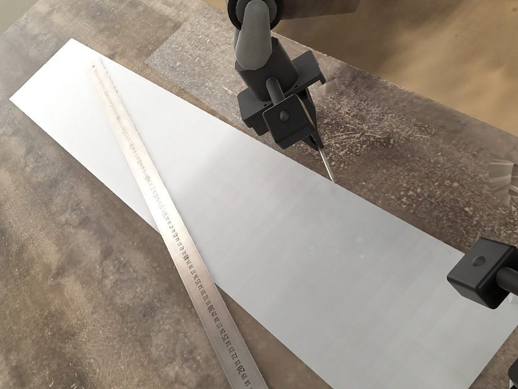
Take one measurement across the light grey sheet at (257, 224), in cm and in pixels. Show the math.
Actual size ≈ 19.4 cm
Edge pixels: (222, 289), (293, 160)
Size in pixels = √((293 - 222)² + (289 - 160)²) = 147 px
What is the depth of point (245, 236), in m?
0.876
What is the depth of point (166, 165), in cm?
105.2
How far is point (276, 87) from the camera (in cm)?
74.3
